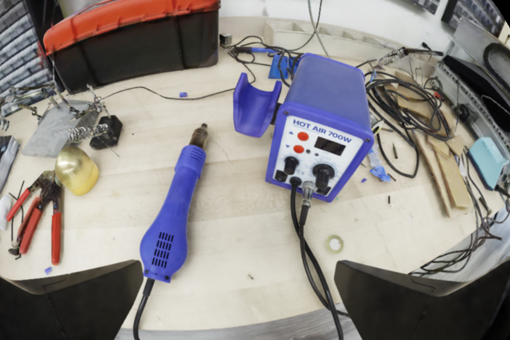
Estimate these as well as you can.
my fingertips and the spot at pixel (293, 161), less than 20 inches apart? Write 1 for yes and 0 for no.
1

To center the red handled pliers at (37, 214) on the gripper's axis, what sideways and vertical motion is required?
left: 13.6 inches, down: 1.0 inches

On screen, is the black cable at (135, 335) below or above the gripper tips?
below

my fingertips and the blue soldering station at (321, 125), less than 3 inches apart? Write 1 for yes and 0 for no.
0

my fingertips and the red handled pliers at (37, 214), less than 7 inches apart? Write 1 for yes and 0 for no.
0

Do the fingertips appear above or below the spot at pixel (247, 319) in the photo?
above

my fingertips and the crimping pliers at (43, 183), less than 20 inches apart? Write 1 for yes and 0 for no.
1

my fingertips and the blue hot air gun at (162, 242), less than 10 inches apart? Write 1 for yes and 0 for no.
1

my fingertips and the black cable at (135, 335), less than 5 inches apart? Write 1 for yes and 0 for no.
0

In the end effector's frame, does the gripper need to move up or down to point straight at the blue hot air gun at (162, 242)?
down

